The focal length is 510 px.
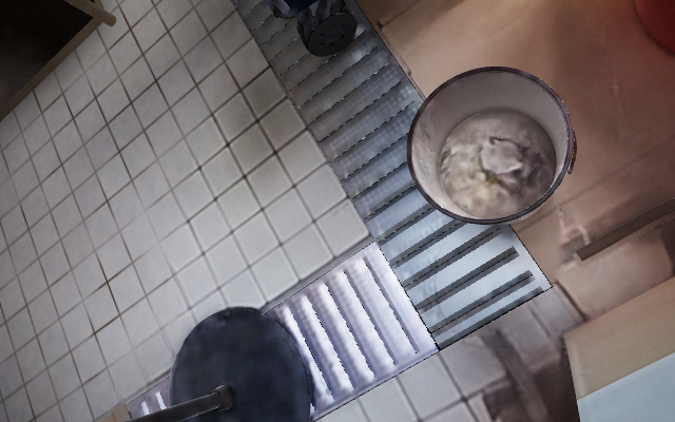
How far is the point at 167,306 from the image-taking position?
142.3 cm

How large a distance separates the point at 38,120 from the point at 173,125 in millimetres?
596

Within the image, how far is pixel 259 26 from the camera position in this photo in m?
1.421

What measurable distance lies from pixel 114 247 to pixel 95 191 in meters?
0.201

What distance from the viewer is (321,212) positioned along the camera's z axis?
1271 mm

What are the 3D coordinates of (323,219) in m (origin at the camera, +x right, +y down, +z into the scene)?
(-0.036, 0.022, 1.266)

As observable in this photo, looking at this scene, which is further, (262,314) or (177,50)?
(177,50)

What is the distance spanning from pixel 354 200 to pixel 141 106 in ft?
2.556

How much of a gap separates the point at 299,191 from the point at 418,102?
1.217 feet

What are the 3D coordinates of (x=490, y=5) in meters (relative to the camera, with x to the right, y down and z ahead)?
(0.354, -0.473, 1.167)

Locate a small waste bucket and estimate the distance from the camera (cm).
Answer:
(425,159), 95.1 cm

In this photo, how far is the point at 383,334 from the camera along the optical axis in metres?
1.169

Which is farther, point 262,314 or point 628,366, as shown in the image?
point 262,314

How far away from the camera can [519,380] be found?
3.425ft

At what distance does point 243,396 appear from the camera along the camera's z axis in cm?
122.8

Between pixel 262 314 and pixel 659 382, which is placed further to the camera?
pixel 262 314

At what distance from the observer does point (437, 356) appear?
3.658 feet

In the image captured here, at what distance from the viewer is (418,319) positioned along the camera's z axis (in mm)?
1145
